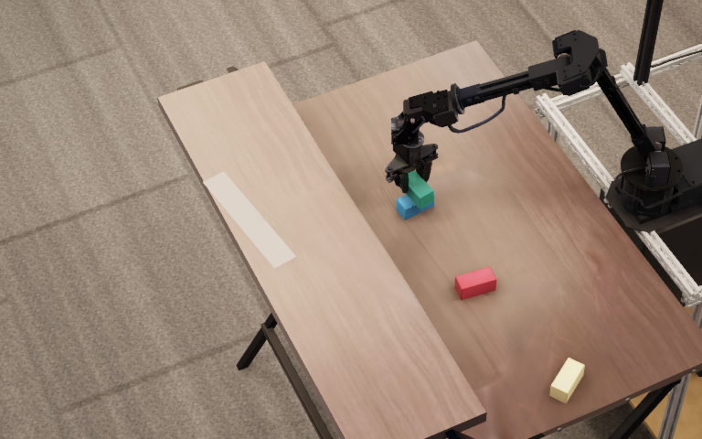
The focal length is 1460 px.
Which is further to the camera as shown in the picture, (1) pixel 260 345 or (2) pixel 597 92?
(1) pixel 260 345

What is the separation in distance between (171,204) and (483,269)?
1268 mm

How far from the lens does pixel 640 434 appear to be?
9.922 feet

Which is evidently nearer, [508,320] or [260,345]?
[508,320]

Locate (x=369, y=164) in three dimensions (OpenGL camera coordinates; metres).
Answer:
(0.033, 0.096, -2.552)

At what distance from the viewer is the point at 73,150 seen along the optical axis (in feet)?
11.705

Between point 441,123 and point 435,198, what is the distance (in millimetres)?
242

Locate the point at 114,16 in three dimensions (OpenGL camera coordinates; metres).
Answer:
(-0.625, 0.535, -3.873)

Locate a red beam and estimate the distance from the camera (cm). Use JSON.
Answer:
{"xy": [466, 288], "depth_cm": 233.8}

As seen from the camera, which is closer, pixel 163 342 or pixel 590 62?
pixel 590 62

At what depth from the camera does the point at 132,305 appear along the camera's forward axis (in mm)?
3262

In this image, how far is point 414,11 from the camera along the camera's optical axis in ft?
12.678

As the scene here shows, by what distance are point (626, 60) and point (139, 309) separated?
4.597 feet

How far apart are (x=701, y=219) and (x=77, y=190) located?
1492 mm

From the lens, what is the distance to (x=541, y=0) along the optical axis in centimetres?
388.2

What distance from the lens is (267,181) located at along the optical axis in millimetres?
2361

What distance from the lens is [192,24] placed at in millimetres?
3849

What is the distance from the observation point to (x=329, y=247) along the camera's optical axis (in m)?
2.271

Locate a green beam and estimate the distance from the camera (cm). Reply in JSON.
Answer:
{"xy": [416, 194], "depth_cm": 241.5}
